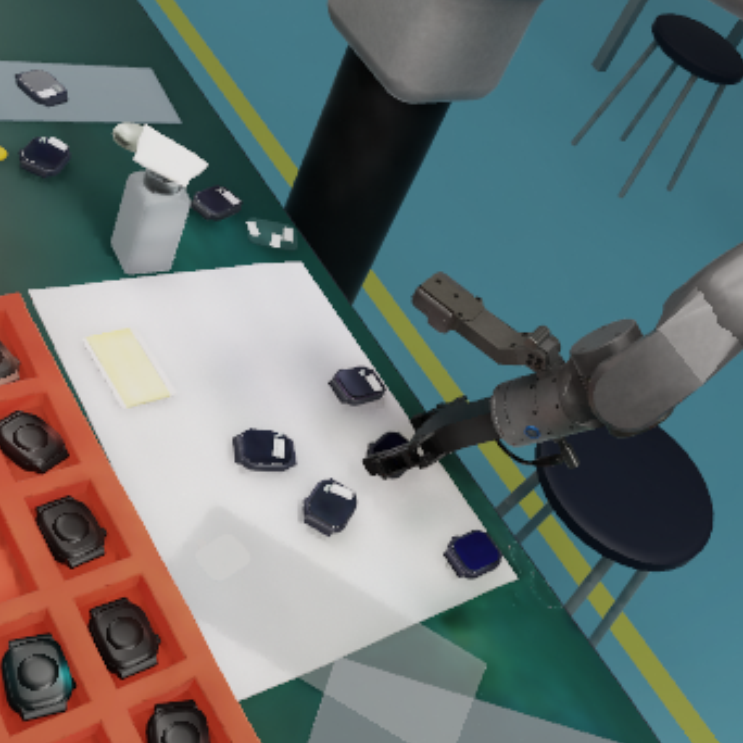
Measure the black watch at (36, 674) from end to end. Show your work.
Actual span ≈ 5.4 cm
Edges: (27, 637), (47, 716)
Span in the image = √((47 − 27)² + (716 − 637)²) = 81 px
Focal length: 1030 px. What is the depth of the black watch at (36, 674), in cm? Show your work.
Depth = focal length × actual span ÷ span in the image = 1030 × 5.4 ÷ 81 = 68.7 cm
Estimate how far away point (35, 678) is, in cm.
65.9
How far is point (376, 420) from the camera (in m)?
1.01
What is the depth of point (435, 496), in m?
0.98
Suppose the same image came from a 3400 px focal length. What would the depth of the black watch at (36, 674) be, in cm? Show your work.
Depth = focal length × actual span ÷ span in the image = 3400 × 5.4 ÷ 81 = 226.7 cm
